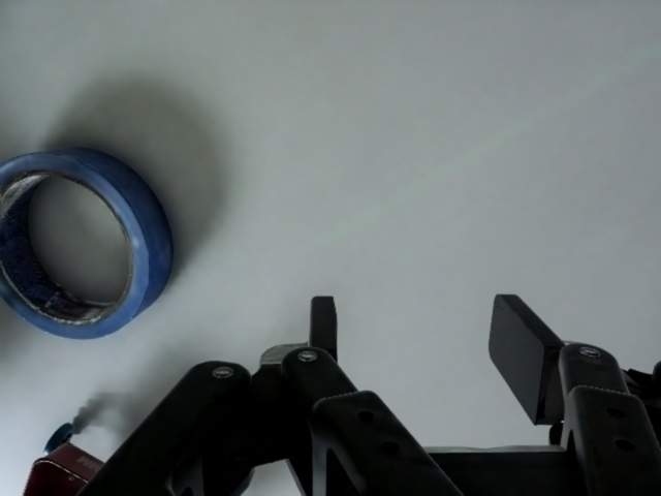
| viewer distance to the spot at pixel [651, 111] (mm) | 214 |
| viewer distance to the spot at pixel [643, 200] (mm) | 224 |
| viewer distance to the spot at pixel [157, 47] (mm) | 248 |
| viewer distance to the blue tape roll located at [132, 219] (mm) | 248 |
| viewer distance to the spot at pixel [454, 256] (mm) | 247 |
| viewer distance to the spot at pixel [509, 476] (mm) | 88 |
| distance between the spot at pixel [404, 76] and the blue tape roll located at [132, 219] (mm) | 138 |
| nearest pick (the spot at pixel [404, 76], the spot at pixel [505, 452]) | spot at pixel [505, 452] |
